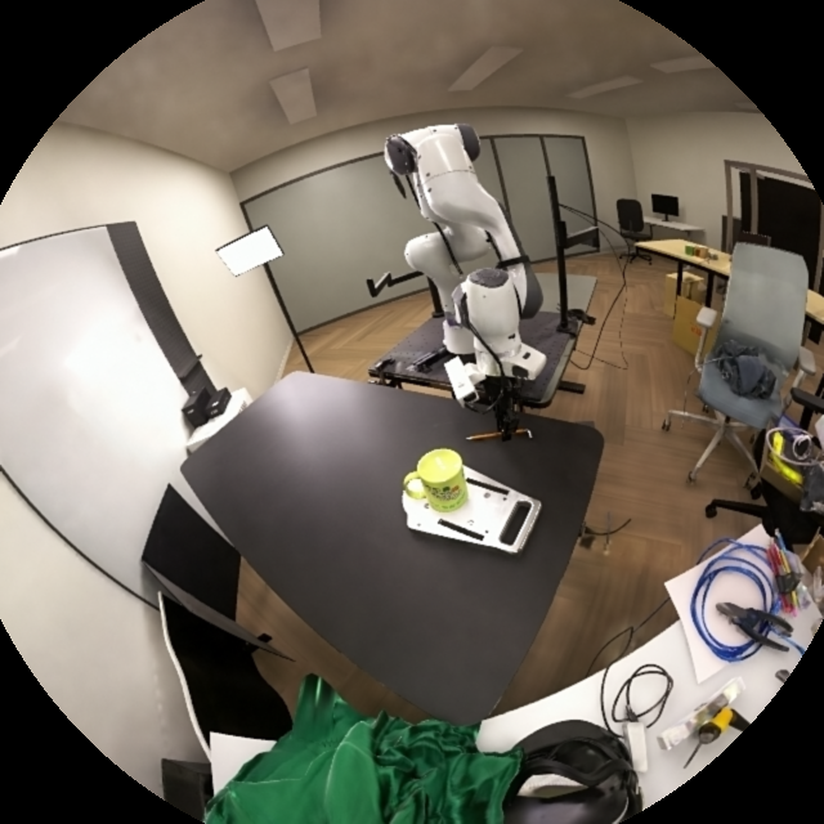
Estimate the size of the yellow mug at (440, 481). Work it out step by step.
True size ≈ 12.0 cm
Edge pixels: (418, 462), (464, 502)
Size in pixels = √((464 − 418)² + (502 − 462)²) = 61 px
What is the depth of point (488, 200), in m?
0.492
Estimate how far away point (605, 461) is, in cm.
145.2
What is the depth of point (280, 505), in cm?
74.7
